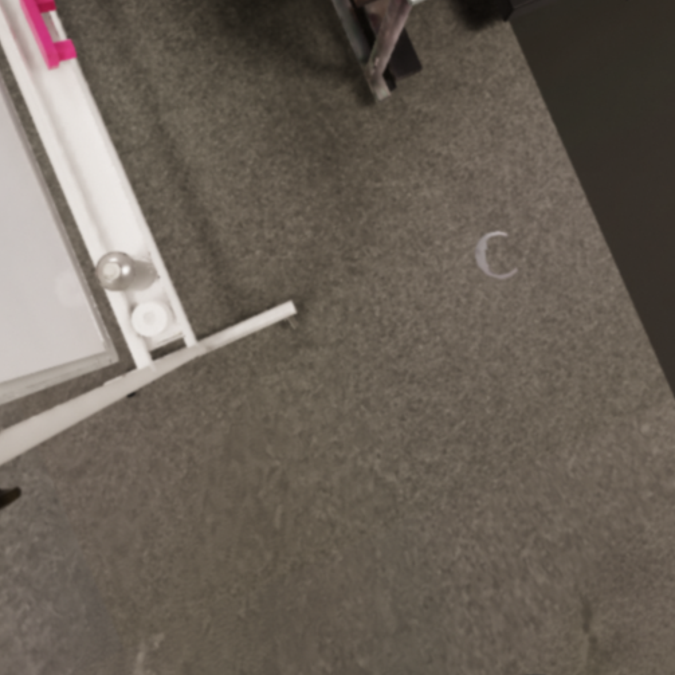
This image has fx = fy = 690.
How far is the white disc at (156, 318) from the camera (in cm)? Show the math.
True size ≈ 6.9 cm
Endpoints: (131, 318), (171, 318)
Apparent size = 171 − 131 = 40 px
Depth = focal length × true size / apparent size = 690 × 6.9 / 40 = 119.0 cm
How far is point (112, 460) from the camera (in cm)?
191.4
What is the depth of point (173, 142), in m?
1.951
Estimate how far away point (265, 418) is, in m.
1.937
